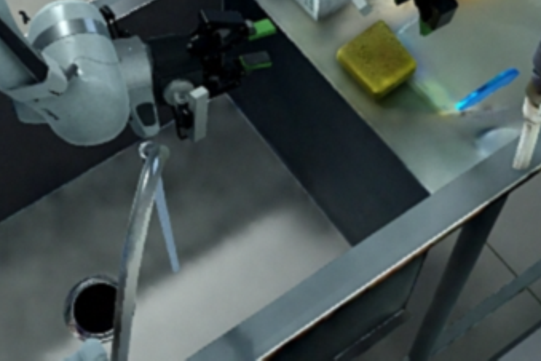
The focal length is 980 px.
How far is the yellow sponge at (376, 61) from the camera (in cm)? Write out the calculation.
Real size ≈ 9.2 cm
Endpoints: (357, 36), (396, 85)
Size in the image = √((396 - 357)² + (85 - 36)²) = 63 px
Depth = focal length · real size / size in the image = 980 · 9.2 / 63 = 143.1 cm
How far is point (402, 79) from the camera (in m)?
1.361
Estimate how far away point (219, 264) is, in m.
1.598
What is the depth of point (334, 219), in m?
1.615
